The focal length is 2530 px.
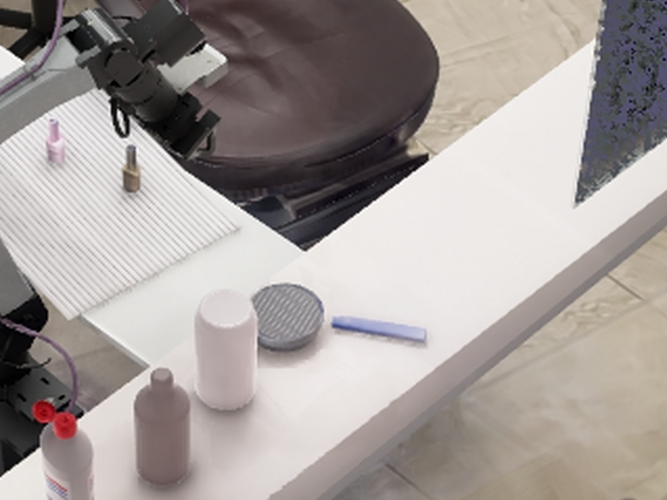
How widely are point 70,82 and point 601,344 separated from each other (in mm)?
1677

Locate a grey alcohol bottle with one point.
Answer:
(67, 482)

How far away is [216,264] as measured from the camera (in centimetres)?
349.5

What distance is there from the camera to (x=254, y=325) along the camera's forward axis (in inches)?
119.55

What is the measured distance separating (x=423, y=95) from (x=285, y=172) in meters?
0.265

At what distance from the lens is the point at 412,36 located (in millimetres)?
3992

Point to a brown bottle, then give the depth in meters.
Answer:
[170, 452], 2.986 meters

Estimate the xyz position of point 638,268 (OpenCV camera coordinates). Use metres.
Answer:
(0.548, 0.034, 4.539)

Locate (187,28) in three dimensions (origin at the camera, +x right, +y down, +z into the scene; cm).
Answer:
(-17.4, -26.4, 303.8)

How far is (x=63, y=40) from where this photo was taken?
2.982m

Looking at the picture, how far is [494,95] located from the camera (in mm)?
4837

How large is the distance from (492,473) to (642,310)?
468 mm

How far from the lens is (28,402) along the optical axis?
3.252 meters

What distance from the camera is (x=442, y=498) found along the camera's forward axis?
4.170 meters

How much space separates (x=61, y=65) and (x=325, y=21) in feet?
3.547

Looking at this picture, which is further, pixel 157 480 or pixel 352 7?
pixel 352 7

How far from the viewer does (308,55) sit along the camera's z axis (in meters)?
3.940
